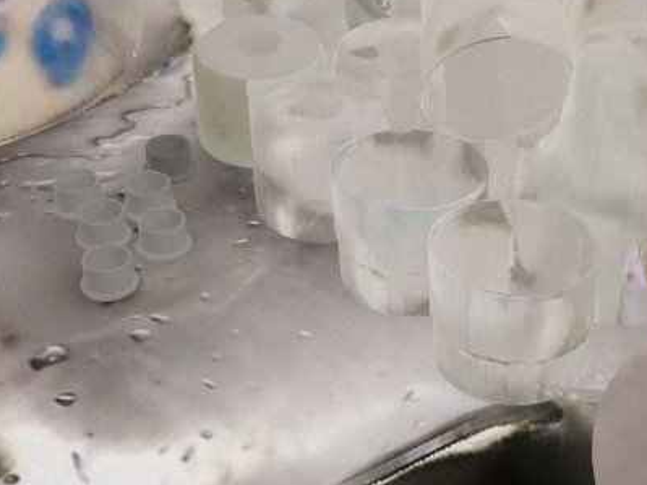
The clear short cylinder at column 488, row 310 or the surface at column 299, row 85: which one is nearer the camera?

clear short cylinder at column 488, row 310

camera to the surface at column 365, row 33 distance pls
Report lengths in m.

0.698

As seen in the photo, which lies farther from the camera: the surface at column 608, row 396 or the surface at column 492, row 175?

surface at column 492, row 175

